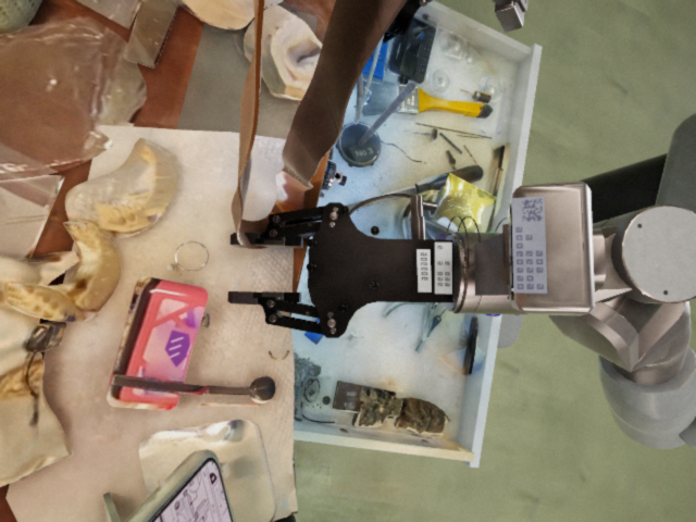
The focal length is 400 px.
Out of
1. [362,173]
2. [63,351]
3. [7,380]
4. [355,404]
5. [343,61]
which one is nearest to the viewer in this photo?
[343,61]

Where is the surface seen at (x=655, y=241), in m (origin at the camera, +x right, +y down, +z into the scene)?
(0.184, -0.011, 0.237)

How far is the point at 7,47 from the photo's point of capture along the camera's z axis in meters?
0.26

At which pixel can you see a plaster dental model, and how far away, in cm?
(102, 278), 26.3 cm

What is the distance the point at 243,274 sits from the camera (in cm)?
29.7

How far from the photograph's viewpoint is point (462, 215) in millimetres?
540

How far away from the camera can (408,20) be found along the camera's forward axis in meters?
0.53

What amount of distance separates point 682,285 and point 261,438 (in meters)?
0.29

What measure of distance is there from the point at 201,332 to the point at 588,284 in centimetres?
24.6

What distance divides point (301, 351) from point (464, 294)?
1.240 ft

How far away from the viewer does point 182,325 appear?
9.83 inches

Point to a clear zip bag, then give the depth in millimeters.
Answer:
(71, 74), 273 millimeters

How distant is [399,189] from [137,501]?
0.52 m

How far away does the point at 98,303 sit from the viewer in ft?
0.86

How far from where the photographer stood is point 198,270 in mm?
285

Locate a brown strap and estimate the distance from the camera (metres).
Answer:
[363, 32], 0.082 metres

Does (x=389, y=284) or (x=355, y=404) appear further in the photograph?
(x=355, y=404)

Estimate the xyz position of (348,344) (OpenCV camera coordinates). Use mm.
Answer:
(1, 127, 605)

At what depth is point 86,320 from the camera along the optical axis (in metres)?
0.26

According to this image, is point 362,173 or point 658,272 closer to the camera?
point 658,272
